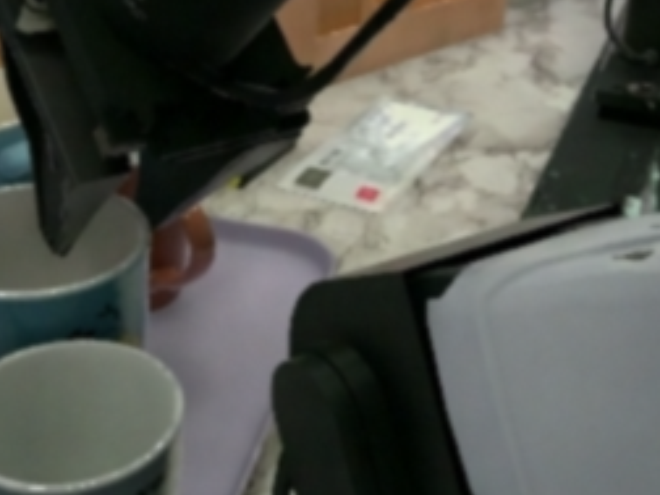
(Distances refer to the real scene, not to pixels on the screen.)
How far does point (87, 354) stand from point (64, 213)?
0.154ft

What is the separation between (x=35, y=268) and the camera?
0.393 meters

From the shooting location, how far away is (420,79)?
79.4 cm

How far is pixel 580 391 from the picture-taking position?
0.184 m

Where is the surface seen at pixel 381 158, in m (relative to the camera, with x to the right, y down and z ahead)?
(0.033, -0.058, 0.653)

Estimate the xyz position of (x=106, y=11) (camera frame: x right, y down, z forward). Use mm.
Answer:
(-67, -70, 292)

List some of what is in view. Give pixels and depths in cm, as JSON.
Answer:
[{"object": "cup", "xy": [43, 475], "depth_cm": 33.3}, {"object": "white package", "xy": [354, 153], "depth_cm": 65.8}]

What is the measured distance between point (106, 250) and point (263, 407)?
0.102 meters

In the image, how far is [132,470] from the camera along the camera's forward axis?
0.272 metres

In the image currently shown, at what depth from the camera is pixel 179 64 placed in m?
0.294

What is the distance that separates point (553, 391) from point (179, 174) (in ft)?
0.700

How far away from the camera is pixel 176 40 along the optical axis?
28.9cm

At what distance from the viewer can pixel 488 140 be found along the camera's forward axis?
699 mm

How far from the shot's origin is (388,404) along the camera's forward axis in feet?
0.752
